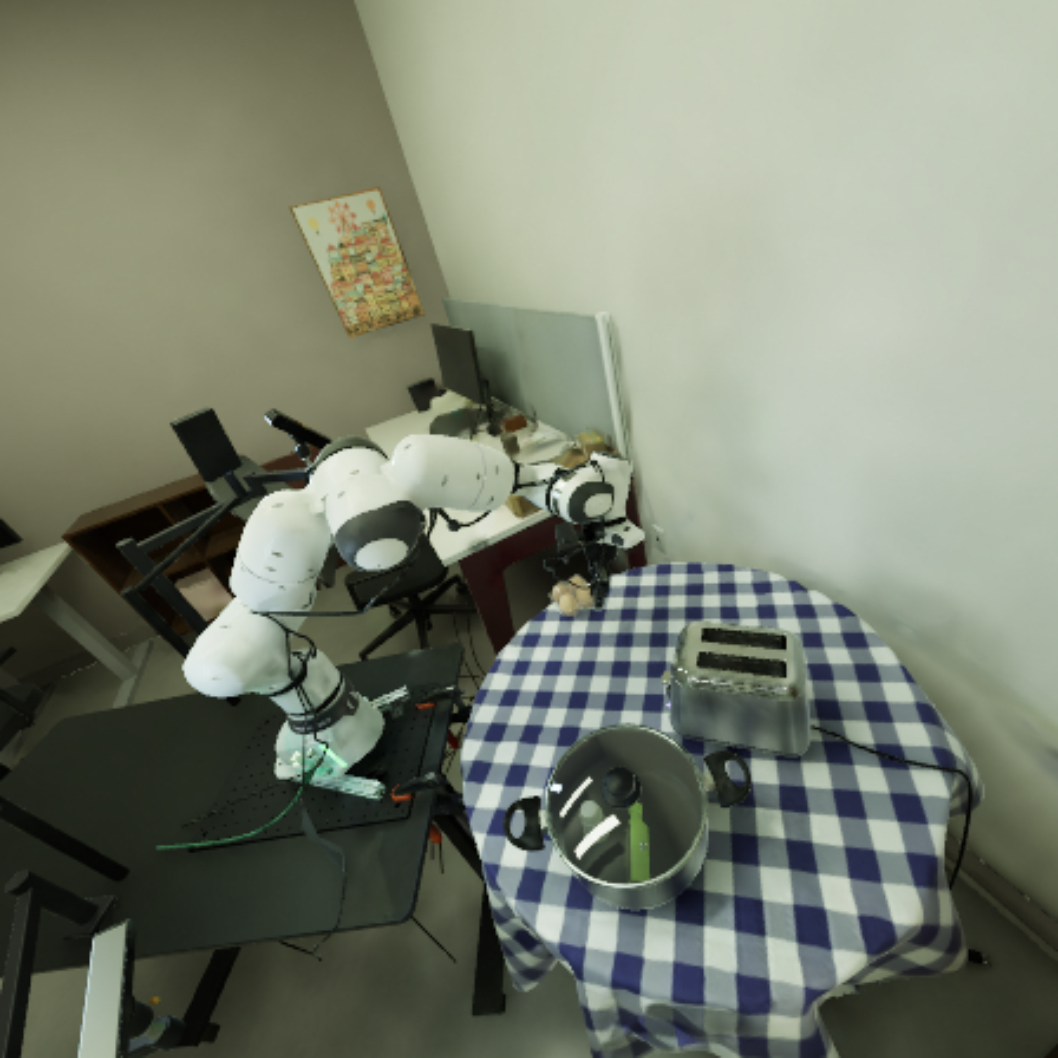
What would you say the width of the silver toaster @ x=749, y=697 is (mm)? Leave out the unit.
256
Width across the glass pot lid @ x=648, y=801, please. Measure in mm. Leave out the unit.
243
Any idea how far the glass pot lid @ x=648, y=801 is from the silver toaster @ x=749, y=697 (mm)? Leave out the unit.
226
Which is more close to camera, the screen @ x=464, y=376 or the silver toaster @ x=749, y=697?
silver toaster
